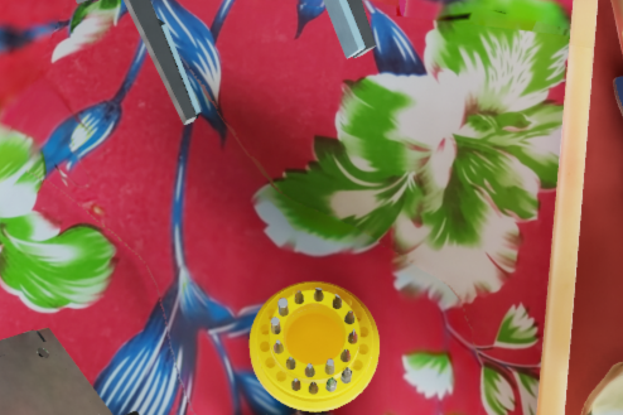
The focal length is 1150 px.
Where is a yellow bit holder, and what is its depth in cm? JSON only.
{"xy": [331, 319], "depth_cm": 49.2}
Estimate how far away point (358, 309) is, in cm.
49.1
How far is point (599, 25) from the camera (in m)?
0.539
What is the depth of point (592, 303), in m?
0.490
